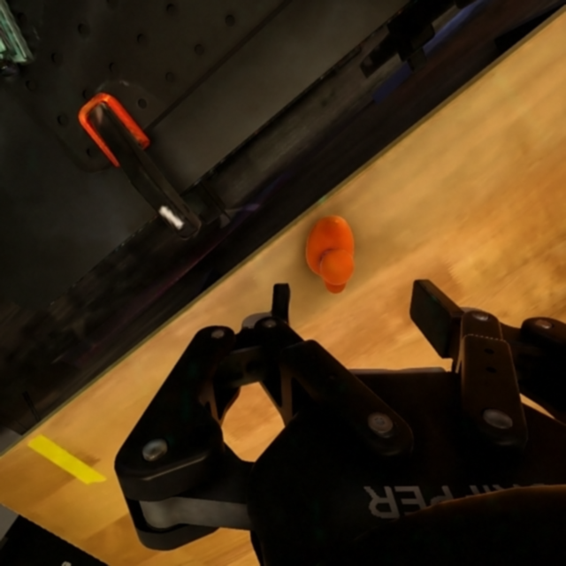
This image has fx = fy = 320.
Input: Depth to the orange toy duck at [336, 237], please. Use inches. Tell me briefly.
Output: The distance from the camera to the orange toy duck at [336, 237] is 9.1 inches.
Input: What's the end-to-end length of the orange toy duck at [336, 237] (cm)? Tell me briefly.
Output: The object referred to as the orange toy duck at [336, 237] is roughly 5.4 centimeters long.
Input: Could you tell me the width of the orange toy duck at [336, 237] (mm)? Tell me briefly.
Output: The orange toy duck at [336, 237] has a width of 35 millimeters.
